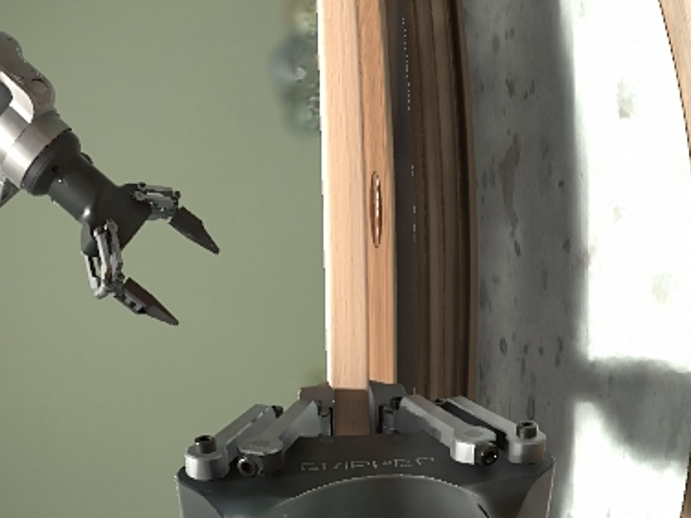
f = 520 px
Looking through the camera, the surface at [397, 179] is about 0.381 m away.
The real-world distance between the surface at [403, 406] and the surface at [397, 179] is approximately 0.250 m.
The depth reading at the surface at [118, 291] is 0.407 m.
